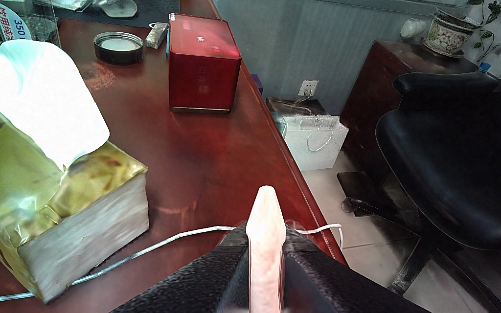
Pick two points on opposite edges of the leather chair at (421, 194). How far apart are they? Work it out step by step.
Actual span ~ 67.9 cm
Opposite edges: (421, 72), (421, 271)
Apparent span = 271 - 72 = 199 px
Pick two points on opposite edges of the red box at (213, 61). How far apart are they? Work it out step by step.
Actual span ~ 9.6 cm
Opposite edges: (168, 60), (240, 63)
Apparent span = sqrt((240 - 168)**2 + (63 - 60)**2) = 72 px
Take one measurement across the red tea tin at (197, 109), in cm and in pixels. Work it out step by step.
Actual span ~ 9.2 cm
Opposite edges: (169, 108), (230, 112)
Apparent span = sqrt((230 - 169)**2 + (112 - 108)**2) = 61 px
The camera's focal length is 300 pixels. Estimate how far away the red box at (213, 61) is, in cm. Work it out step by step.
Depth = focal length * actual span / apparent span = 300 * 9.6 / 72 = 40.0 cm
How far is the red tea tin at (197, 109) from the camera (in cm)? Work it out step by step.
Depth = focal length * actual span / apparent span = 300 * 9.2 / 61 = 45.2 cm
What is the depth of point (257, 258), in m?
0.072
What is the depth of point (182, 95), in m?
0.431
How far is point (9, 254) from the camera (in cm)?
19.5
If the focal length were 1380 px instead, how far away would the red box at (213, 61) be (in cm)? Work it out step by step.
Depth = focal length * actual span / apparent span = 1380 * 9.6 / 72 = 184.0 cm
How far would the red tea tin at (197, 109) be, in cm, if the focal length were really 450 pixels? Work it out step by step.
Depth = focal length * actual span / apparent span = 450 * 9.2 / 61 = 67.9 cm
